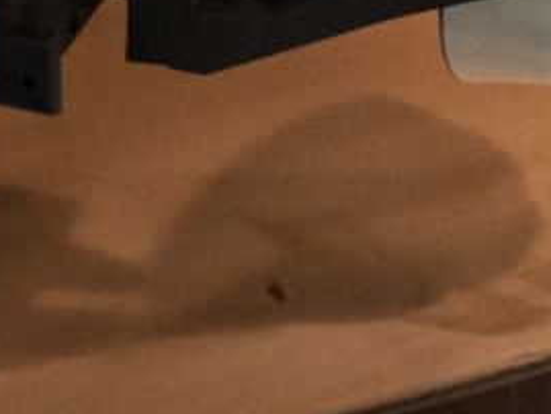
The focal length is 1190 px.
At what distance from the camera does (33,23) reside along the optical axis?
23.3 centimetres

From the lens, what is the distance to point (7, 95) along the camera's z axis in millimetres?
231

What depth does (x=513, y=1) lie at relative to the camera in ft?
0.811

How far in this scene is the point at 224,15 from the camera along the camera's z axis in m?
0.242

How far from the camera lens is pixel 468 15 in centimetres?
25.4

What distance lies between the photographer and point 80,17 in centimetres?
25.9

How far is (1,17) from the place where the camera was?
0.220m

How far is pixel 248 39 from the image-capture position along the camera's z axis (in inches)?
9.70

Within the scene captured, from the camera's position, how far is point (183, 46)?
0.806 ft
